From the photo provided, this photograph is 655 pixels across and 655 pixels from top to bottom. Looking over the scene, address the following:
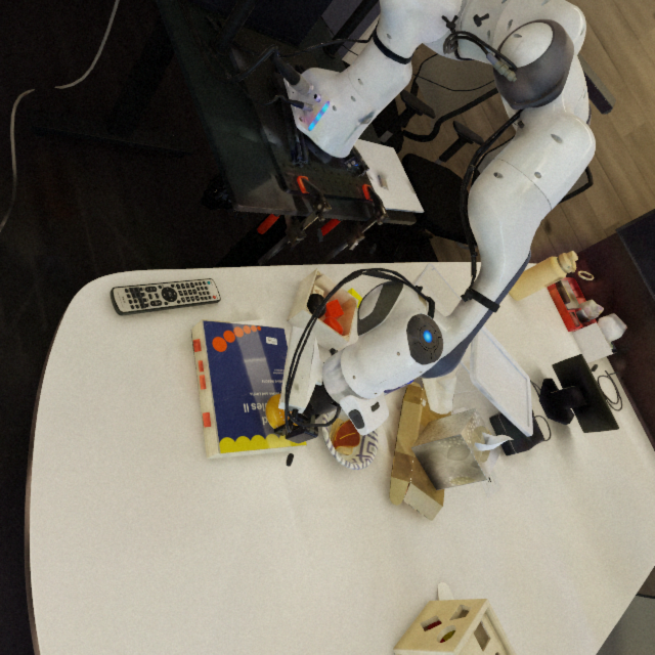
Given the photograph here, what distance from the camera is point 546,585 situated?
127.3 cm

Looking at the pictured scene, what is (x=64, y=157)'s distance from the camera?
1764 millimetres

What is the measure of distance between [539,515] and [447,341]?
0.921m

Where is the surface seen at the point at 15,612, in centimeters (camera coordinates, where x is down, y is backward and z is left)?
(67.6, -116.8, 74.0)

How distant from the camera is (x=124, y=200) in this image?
6.070 ft

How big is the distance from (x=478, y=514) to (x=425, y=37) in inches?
41.76

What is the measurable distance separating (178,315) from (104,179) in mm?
1204

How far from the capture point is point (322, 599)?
0.854 m

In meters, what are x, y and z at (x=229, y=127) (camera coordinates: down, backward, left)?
(-0.401, -0.987, 0.196)

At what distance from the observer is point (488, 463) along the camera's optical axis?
1.028 metres

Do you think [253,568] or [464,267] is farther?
[464,267]

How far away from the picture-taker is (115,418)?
757 mm

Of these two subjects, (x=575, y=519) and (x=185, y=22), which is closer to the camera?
(x=185, y=22)

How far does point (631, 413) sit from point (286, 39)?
2062 mm

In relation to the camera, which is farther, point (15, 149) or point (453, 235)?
point (453, 235)

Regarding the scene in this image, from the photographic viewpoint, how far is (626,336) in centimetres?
223.2

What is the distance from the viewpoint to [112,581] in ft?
2.183

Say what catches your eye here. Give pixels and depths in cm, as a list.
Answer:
- grey tissue box [455, 448]: 101.5 cm
- brown cardboard box [419, 488]: 104.3 cm
- white plastic lid [494, 380]: 130.8 cm
